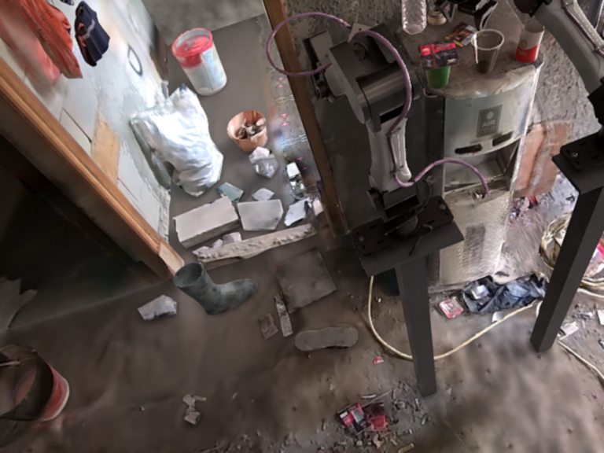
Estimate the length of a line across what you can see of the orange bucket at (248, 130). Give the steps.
Actual size ≈ 20.8 cm
Edges: (231, 138), (265, 124)
Size in the image = √((265 - 231)² + (138 - 124)²) = 37 px
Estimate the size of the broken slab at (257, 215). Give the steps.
Actual size ≈ 22.6 cm
Edges: (240, 217), (283, 213)
Size in the image = √((283 - 240)² + (217 - 213)²) = 43 px
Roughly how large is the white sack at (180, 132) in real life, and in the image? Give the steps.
Actual size ≈ 50.1 cm
Edges: (161, 103), (213, 183)
Size in the image = √((213 - 161)² + (183 - 103)²) = 95 px
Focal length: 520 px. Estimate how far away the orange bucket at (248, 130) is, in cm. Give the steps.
Distance = focal length · actual size / size in the image = 520 · 20.8 / 37 = 292.3 cm
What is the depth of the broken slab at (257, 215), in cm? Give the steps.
Distance = focal length · actual size / size in the image = 520 · 22.6 / 43 = 273.3 cm
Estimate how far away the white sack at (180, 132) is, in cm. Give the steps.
Distance = focal length · actual size / size in the image = 520 · 50.1 / 95 = 274.2 cm
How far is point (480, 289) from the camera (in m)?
2.073
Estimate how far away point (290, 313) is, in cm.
227.8
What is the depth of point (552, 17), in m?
0.992
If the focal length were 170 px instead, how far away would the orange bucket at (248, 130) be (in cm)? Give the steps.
Distance = focal length · actual size / size in the image = 170 · 20.8 / 37 = 95.6 cm
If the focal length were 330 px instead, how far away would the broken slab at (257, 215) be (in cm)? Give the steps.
Distance = focal length · actual size / size in the image = 330 · 22.6 / 43 = 173.4 cm
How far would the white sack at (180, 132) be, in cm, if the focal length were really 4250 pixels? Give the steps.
Distance = focal length · actual size / size in the image = 4250 · 50.1 / 95 = 2241.3 cm
